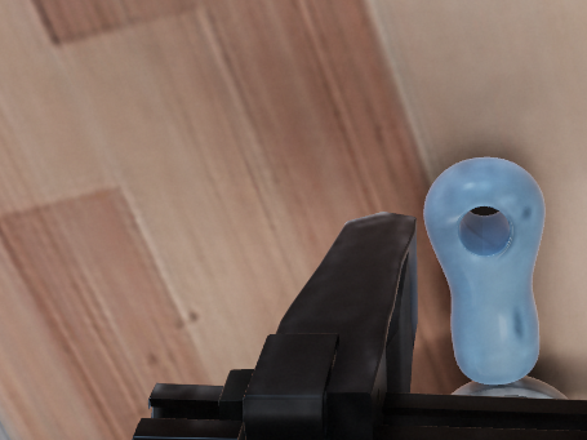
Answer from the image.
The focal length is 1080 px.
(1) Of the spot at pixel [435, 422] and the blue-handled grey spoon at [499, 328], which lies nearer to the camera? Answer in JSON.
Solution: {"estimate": "spot at pixel [435, 422]"}
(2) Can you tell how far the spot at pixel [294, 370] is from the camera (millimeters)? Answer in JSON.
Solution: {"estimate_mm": 135}
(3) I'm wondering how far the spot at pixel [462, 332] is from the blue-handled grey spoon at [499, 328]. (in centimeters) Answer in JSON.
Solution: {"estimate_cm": 0.8}
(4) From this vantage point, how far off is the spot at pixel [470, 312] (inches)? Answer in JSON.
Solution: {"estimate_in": 8.1}
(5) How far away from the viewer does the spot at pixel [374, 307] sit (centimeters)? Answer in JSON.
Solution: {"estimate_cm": 14.8}
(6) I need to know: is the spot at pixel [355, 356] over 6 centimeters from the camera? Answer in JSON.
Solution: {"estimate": true}
